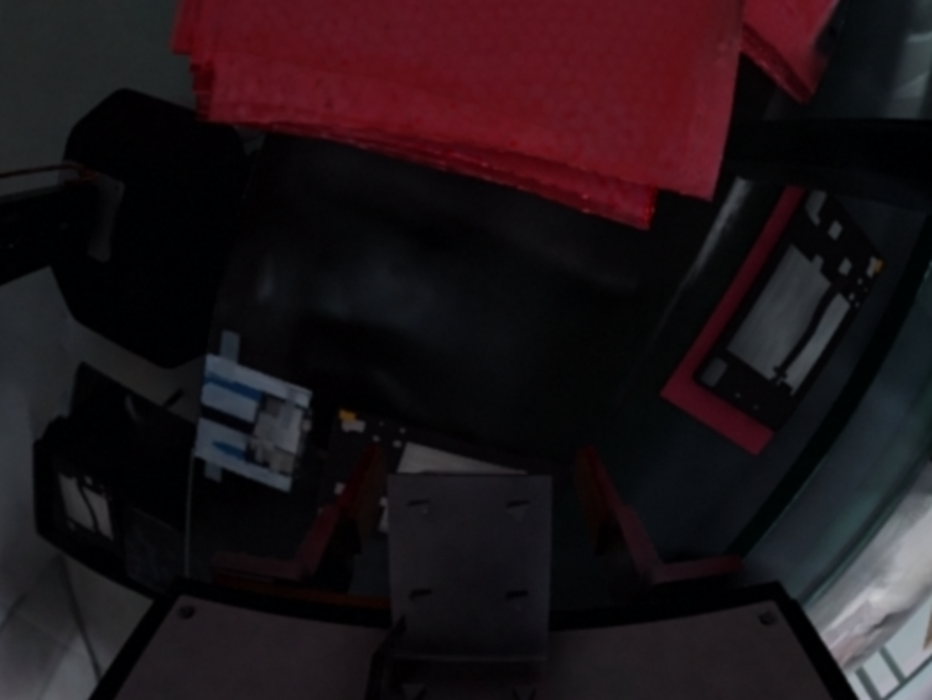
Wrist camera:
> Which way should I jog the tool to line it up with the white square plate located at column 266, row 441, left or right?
left
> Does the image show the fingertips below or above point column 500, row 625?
above
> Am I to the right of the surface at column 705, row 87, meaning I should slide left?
nope
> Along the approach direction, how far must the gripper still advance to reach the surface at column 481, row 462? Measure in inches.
9.6 inches
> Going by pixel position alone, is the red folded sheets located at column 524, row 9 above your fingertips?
yep
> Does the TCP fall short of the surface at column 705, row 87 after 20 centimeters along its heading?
nope
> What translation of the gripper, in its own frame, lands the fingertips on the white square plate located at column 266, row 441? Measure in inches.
8.6 inches left; 4.7 inches down; 8.8 inches forward
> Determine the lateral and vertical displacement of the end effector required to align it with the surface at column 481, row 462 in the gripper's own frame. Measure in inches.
0.1 inches left; 5.7 inches down
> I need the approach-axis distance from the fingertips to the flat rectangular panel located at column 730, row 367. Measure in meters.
0.249 meters
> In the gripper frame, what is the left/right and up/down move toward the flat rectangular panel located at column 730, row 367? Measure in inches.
9.8 inches right; 1.9 inches down
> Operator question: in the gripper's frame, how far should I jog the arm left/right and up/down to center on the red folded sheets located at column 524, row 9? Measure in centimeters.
2.1 centimeters right; 20.2 centimeters up
